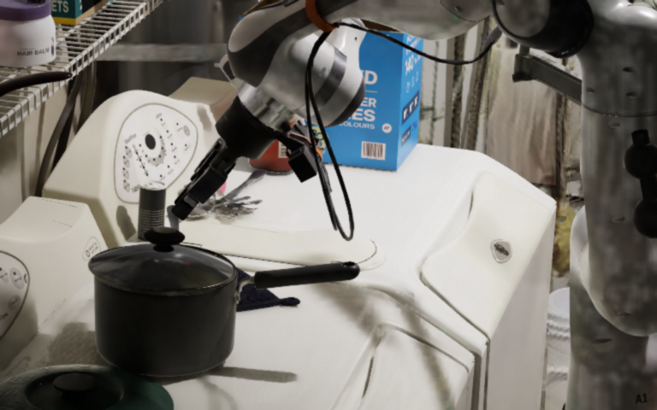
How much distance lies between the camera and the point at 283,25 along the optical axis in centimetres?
227.6

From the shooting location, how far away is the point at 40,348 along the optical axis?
8.199 feet

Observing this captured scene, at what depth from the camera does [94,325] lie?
2.581 meters

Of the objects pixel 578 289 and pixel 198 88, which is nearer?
pixel 578 289

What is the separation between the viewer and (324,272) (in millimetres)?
2445

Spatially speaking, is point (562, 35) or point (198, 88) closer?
point (562, 35)

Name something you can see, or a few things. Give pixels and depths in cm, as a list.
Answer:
- small black can (147,202): 285.8 cm
- dark grey pot (205,331): 241.9 cm
- glass lid (199,272): 241.5 cm
- white jar (41,32): 262.5 cm

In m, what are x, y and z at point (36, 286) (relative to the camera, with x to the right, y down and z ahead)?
(-0.400, 0.112, 2.583)

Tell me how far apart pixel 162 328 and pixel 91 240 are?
416 mm

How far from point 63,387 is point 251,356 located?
11.78 inches

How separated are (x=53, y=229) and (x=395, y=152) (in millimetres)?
727

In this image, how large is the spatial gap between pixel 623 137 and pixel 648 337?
0.271 m

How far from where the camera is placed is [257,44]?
2.296 m

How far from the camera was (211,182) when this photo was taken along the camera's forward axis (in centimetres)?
245.4

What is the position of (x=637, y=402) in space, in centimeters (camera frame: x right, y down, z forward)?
(35.8, 23.0, 218.6)

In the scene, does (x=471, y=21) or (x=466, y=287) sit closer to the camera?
(x=471, y=21)

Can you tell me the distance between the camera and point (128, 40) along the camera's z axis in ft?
12.037

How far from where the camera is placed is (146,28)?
3.611 m
